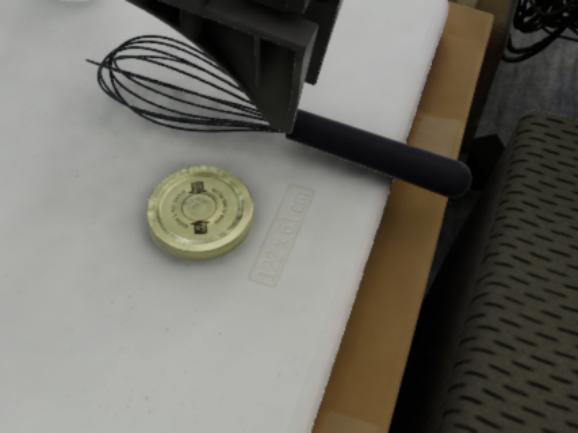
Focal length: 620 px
From the camera, how far is the gold jar lid @ (217, 221), in centimeters? Just the number. 37.2
From the camera, how far is the whisk @ (395, 160), in centimeters? Just the number. 39.1
From the camera, how far is pixel (293, 173), in centimeters? Just the number. 40.8
From the camera, how far is pixel (471, 382), in centimeters? Just the number. 38.5
From the camera, how far is pixel (211, 359), in centimeters? Just the number. 33.2
From the camera, how far is pixel (294, 181), in centimeters? Just the number. 40.4
the camera and pixel (72, 77) less than 21 centimetres apart? (yes/no) No.
